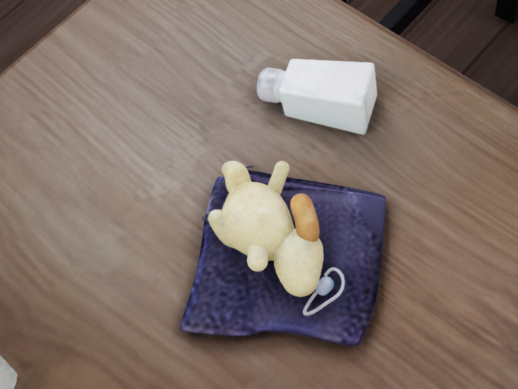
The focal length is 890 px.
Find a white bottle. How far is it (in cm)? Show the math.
Location: (324, 103)
Edges: (260, 73), (375, 100)
Size in the image = √((375 - 260)² + (100 - 73)²) = 118 px
Physical size ≈ 7.6 cm
Distance from the camera = focal length · physical size / size in the image = 890 · 7.6 / 118 = 57.3 cm
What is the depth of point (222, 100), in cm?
60.0
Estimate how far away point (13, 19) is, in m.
1.593
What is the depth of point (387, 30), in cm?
61.5
